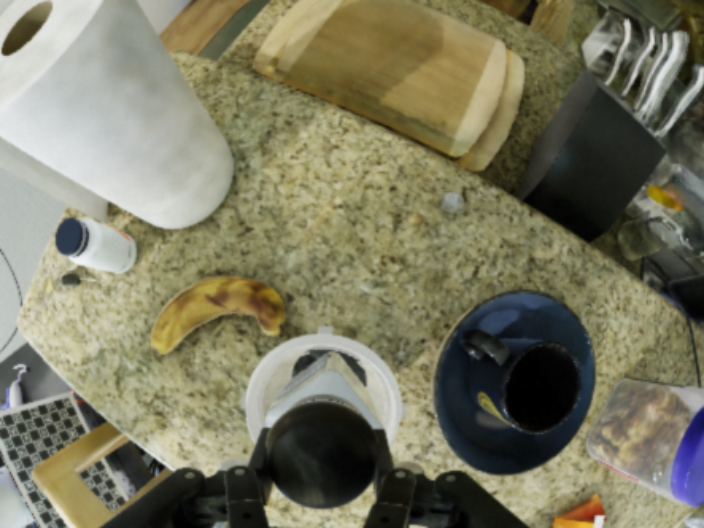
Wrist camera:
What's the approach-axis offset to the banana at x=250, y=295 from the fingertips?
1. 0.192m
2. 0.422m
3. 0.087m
1
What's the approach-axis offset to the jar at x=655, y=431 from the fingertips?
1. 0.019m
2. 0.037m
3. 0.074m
3
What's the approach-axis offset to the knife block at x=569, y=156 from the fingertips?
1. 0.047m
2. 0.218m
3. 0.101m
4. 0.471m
2
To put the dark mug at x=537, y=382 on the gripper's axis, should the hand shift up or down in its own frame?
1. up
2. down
2
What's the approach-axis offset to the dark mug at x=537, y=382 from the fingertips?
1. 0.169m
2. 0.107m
1
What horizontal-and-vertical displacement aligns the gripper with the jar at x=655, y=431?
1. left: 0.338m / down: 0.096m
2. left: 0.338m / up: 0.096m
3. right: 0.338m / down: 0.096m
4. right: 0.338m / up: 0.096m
3
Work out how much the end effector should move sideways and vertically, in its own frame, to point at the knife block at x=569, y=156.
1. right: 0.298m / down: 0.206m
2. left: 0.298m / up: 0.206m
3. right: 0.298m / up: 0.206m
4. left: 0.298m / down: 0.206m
3
